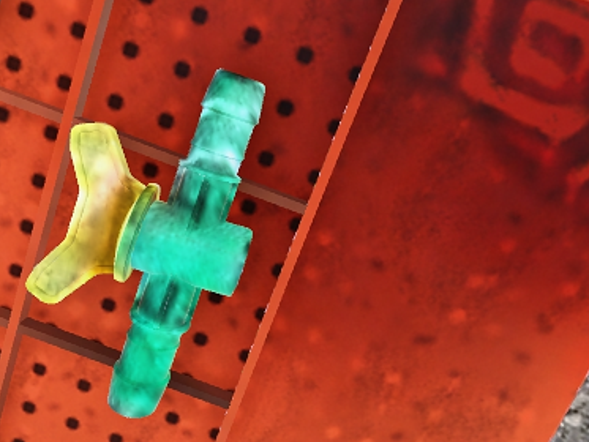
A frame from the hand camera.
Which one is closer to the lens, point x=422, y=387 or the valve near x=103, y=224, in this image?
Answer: Closer: the valve near x=103, y=224
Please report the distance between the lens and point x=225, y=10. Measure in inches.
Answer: 5.2in from the camera.
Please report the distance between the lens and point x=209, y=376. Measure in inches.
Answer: I'd estimate 6.5in.
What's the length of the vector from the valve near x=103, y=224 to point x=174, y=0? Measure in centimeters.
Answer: Around 6.6cm.
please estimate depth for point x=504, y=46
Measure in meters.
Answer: Approximately 0.130m.
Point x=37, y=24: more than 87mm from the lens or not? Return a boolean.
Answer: True
